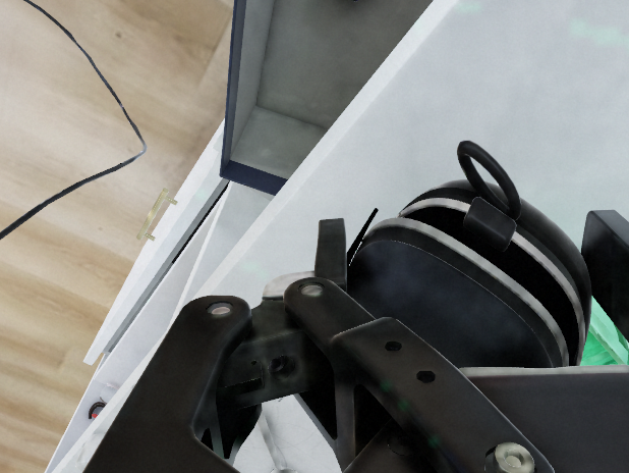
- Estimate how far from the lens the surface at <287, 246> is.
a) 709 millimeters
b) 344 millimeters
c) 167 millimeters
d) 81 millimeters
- b)
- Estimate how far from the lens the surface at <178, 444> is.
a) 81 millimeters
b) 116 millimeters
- a)
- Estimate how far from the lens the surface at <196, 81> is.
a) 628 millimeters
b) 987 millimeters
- b)
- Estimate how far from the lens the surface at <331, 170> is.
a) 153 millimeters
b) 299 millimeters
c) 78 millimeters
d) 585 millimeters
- b)
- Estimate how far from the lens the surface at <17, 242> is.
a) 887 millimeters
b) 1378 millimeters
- b)
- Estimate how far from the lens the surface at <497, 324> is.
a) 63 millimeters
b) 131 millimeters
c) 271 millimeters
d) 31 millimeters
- b)
